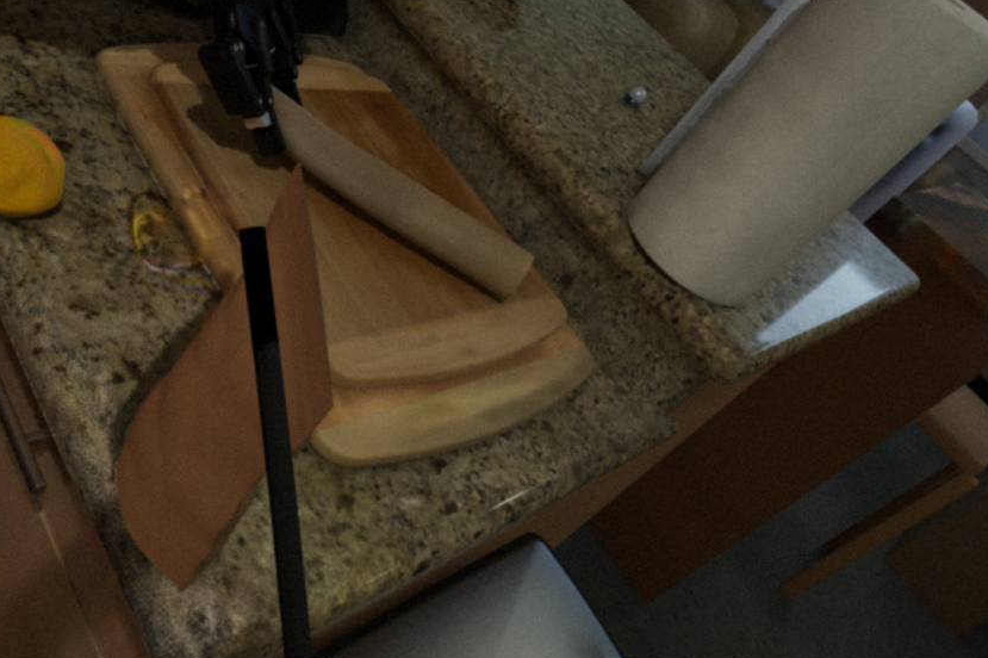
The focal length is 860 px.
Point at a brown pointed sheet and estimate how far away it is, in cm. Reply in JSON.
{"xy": [172, 454], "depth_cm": 44.3}
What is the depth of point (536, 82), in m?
0.906
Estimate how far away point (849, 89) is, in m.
0.622
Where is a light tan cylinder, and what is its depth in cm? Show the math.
Position in the image: (387, 196)
Endpoints: (279, 122), (521, 280)
Size in pixels = √((521 - 279)² + (280 - 122)²) = 289 px
Physical size ≈ 23.3 cm
Depth = focal length × physical size / size in pixels = 860 × 23.3 / 289 = 69.3 cm
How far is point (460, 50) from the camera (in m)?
0.882
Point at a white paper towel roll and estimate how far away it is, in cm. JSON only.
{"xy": [770, 122], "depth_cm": 66.1}
